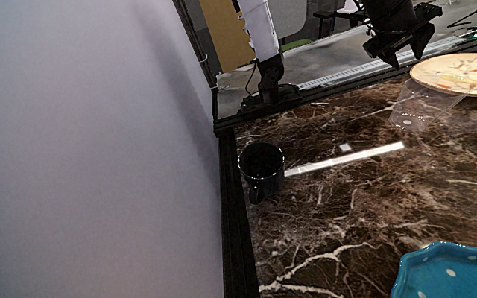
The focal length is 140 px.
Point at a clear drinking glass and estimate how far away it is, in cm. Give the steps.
Position in the image: (428, 106)
Opposite edges: (410, 78), (440, 115)
Span in the image = √((440 − 410)² + (115 − 78)²) = 48 px
Real span ≈ 9.0 cm
Distance from the camera = focal length × real span ÷ span in the image = 140 × 9.0 ÷ 48 = 26.2 cm
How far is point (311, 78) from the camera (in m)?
0.56
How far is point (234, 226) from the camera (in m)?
0.33
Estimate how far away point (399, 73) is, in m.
0.45
